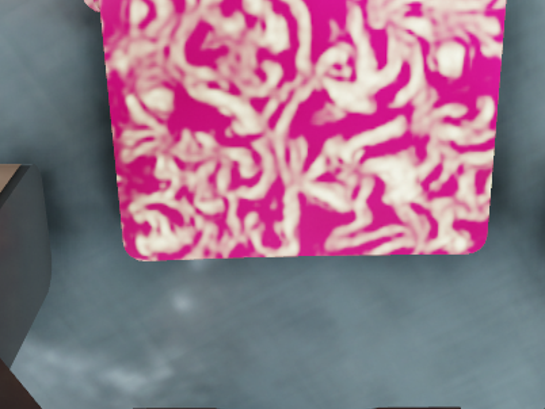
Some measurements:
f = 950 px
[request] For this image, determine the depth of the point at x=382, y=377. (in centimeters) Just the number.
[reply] 16.7
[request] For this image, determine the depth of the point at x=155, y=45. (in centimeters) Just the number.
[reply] 13.7
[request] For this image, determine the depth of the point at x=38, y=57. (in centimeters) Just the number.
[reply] 14.4
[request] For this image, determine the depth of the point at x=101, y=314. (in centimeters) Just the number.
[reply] 16.4
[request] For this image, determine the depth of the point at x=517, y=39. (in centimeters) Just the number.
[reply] 14.0
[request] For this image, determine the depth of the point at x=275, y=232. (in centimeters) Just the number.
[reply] 15.0
